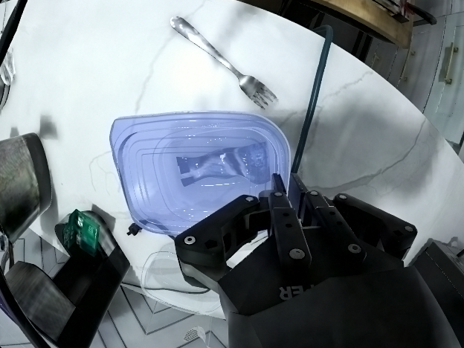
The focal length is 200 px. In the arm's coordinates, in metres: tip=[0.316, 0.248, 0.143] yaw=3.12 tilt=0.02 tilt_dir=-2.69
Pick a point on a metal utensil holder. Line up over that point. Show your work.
Metal utensil holder: at (12, 163)
Where the gripper would land: (268, 149)
Offset right in the image ≈ -0.432 m
Offset up in the image ≈ 0.022 m, after correcting for the viewing angle (in raw pixels, the point is below the landing spot)
Image right, in the arm's axes = (cos(yaw), sin(yaw)) = (cos(3.12), sin(3.12)) = (-1.000, 0.022)
Image up, in the arm's axes = (-sin(yaw), cos(yaw)) = (-0.022, -1.000)
Move = offset right × image right + offset up × image up = -0.432 × (-1.000, 0.022) + 0.022 × (-0.022, -1.000) = (0.432, -0.032) m
Target = tip + move = (0.316, 0.248) + (0.432, -0.032) = (0.748, 0.216) m
Length of the move = √(0.432² + (-0.032)²) = 0.433 m
Lined up already (within 0.02 m)? 0.433 ≥ 0.02, so no
